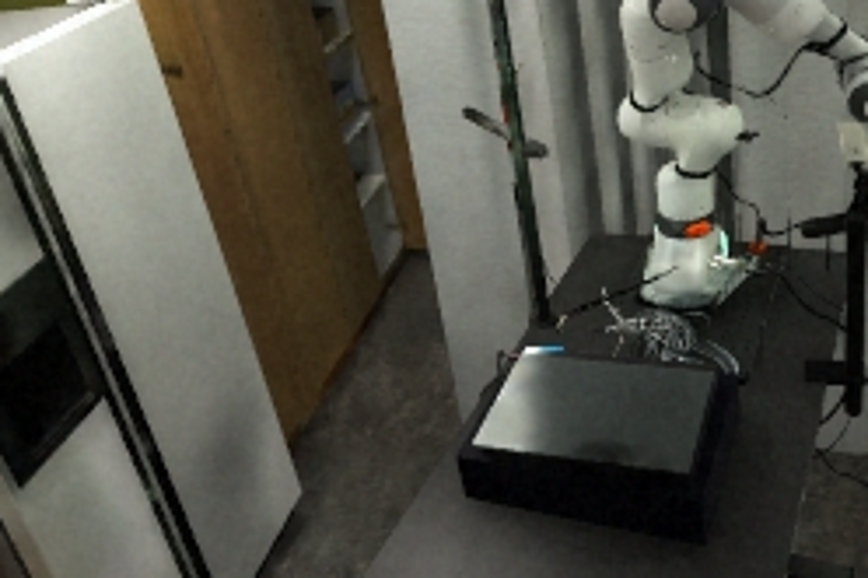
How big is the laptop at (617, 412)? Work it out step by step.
Actual size ≈ 34.6 cm
Opposite edges: (497, 396), (706, 424)
Size in pixels = sqrt((706 - 497)^2 + (424 - 396)^2) = 211 px
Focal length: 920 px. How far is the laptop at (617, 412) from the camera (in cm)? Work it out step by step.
Depth = focal length * actual size / size in pixels = 920 * 34.6 / 211 = 150.9 cm
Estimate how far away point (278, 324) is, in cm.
302.1
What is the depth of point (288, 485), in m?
2.792
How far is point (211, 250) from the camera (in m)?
2.442
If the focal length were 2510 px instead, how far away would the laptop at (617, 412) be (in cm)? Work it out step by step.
Depth = focal length * actual size / size in pixels = 2510 * 34.6 / 211 = 411.6 cm
